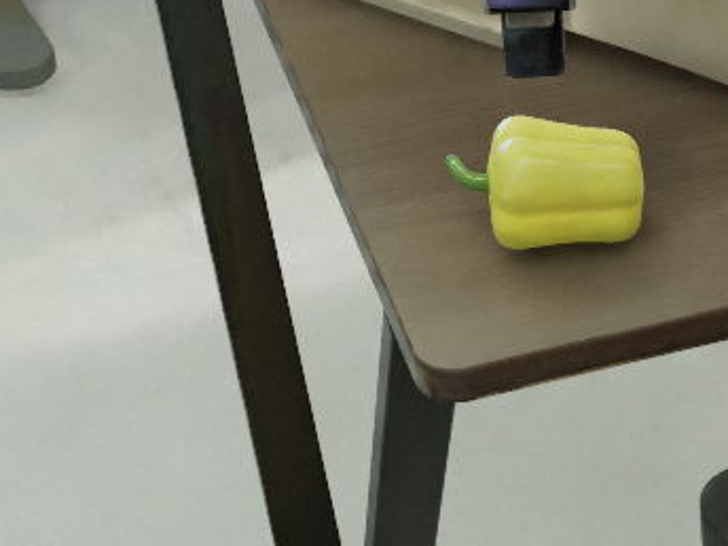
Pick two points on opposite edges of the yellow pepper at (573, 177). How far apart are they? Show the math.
Actual size ≈ 6.8 cm
Opposite edges: (465, 187), (642, 172)
Apparent size = √((642 − 465)² + (187 − 172)²) = 178 px
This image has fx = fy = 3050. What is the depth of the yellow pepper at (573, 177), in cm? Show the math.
Depth = focal length × actual size / apparent size = 3050 × 6.8 / 178 = 116.5 cm
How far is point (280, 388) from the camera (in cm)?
144.6
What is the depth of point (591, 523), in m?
2.082
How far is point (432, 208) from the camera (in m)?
1.196
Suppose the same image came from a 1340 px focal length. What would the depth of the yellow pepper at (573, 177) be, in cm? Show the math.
Depth = focal length × actual size / apparent size = 1340 × 6.8 / 178 = 51.2 cm
